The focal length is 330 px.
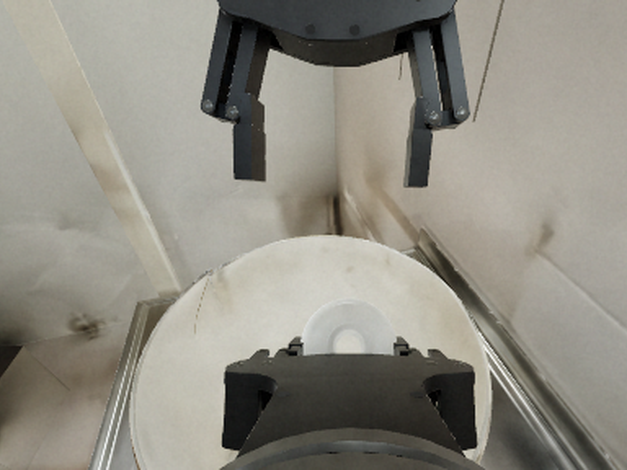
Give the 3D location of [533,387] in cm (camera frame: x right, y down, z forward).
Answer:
(29.5, 20.6, 41.0)

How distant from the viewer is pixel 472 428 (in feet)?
0.337

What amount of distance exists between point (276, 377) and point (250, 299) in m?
0.218

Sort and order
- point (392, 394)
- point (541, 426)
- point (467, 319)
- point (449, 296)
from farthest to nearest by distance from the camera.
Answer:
point (541, 426), point (449, 296), point (467, 319), point (392, 394)

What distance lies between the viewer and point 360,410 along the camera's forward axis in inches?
3.09

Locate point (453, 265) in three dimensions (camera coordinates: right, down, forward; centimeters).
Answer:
(24.9, 5.4, 56.0)

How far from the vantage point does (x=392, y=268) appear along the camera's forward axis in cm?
29.1

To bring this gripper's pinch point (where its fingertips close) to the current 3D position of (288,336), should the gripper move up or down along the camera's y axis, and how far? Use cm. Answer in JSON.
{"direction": "down", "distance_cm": 4.9}

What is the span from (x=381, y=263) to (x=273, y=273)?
103mm

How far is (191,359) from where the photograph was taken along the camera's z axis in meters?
0.275

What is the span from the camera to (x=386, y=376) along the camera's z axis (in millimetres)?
103

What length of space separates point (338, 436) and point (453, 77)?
0.124 metres

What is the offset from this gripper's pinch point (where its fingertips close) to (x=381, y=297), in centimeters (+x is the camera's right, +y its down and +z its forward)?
(4.8, -0.3, 14.1)

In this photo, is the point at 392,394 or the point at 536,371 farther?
the point at 536,371

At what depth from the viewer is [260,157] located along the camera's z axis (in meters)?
0.141

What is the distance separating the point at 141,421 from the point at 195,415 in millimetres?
93

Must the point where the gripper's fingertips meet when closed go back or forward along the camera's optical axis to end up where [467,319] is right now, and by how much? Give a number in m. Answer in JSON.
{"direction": "forward", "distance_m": 0.041}

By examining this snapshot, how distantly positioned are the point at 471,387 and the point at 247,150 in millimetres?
118

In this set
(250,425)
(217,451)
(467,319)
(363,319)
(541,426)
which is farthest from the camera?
(541,426)

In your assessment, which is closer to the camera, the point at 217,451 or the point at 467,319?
the point at 467,319

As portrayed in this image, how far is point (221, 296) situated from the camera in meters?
0.290

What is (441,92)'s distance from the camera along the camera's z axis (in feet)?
0.423

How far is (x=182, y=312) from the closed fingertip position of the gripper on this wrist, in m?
0.143

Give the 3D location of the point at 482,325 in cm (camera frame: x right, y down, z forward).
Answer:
(27.1, 14.6, 49.9)

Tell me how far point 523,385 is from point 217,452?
397mm

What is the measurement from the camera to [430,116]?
0.390ft
